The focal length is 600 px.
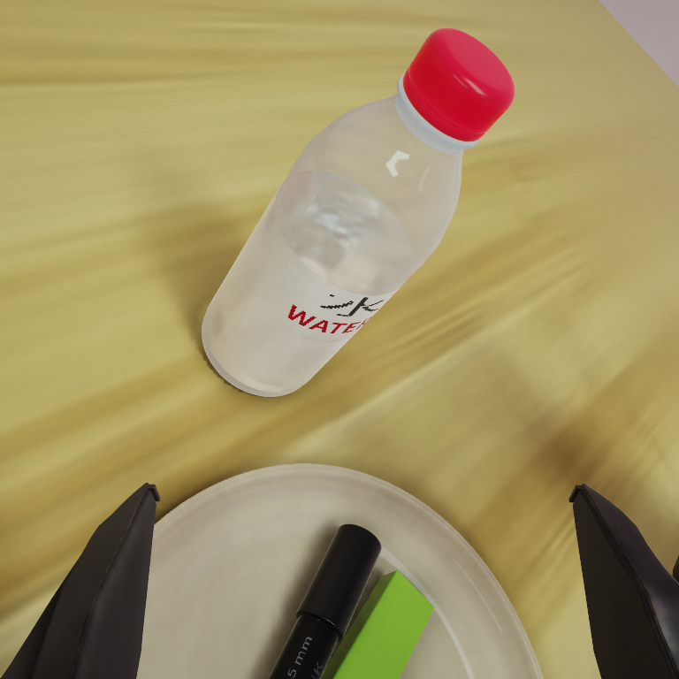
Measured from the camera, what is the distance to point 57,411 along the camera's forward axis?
233 millimetres

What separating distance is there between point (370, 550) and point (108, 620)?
0.156 m

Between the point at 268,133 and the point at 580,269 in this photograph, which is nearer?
the point at 268,133

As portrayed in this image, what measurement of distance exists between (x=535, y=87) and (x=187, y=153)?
464mm

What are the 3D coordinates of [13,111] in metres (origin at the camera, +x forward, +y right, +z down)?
(0.296, -0.160, -0.112)

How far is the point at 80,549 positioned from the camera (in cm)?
21.3

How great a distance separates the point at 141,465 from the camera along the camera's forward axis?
23.8 cm

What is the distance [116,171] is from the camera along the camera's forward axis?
0.308 meters

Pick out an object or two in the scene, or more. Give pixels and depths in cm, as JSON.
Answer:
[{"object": "green block", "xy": [401, 623], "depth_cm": 24.0}, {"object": "black marker pen", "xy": [317, 650], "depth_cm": 21.2}, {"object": "bottle", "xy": [317, 259], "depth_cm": 20.6}]

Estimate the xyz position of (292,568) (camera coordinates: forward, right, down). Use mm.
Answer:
(242, -19, 93)

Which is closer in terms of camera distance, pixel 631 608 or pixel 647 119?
pixel 631 608

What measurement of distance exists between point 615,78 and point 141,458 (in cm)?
83.8

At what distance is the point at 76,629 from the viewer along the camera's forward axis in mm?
88

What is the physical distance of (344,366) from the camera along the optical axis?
316 millimetres

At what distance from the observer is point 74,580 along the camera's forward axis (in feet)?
0.310

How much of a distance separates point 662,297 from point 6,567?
54.2 centimetres

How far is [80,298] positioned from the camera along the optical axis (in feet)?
0.860

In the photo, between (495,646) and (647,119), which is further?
(647,119)
